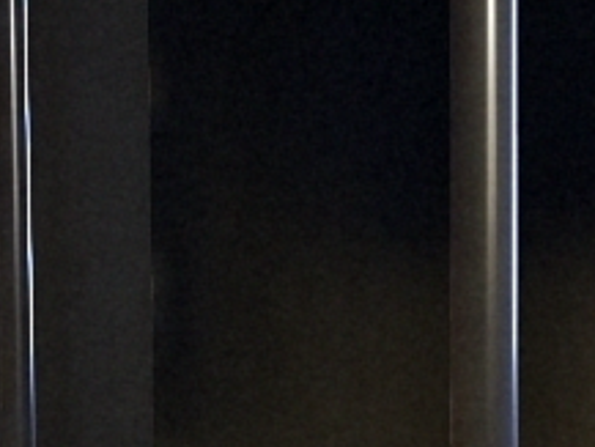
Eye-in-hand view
<question>Estimate the true distance between the surface at (420, 23) and the surface at (330, 141). (in cm) Number only.</question>
<answer>2.5</answer>
<question>Q: distance between the surface at (360, 47) and the surface at (486, 111)? (in cm) Number only.</question>
<answer>6.4</answer>
<question>Check which of the surface at (330, 141) and the surface at (124, 185) is farther from the camera.</question>
<answer>surface at (124, 185)</answer>
<question>What's the camera depth reading for the surface at (486, 111)? (in cm) Number only.</question>
<answer>16.3</answer>
